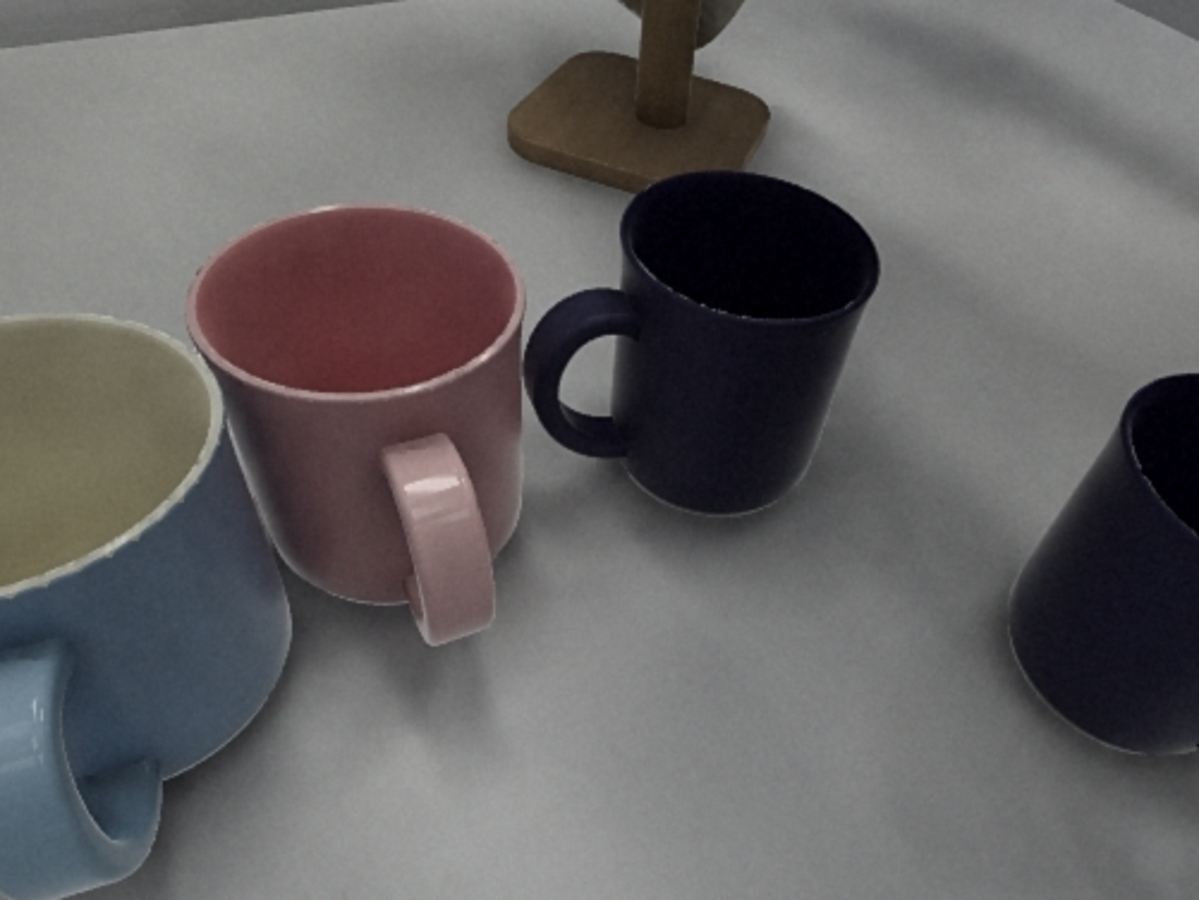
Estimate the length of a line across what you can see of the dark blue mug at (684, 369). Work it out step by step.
Actual size ≈ 11.3 cm
Edges: (632, 475), (779, 179)
Size in the image = √((779 − 632)² + (475 − 179)²) = 330 px
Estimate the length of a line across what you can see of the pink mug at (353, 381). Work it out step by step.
Actual size ≈ 11.4 cm
Edges: (351, 600), (356, 203)
Size in the image = √((356 − 351)² + (600 − 203)²) = 397 px
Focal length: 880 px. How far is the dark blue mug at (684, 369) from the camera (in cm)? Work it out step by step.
Distance = focal length × actual size ÷ size in the image = 880 × 11.3 ÷ 330 = 30.1 cm
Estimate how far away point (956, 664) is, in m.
0.288
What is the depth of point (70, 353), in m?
0.207
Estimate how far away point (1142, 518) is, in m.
0.224
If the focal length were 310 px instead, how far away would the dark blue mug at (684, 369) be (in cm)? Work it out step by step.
Distance = focal length × actual size ÷ size in the image = 310 × 11.3 ÷ 330 = 10.6 cm
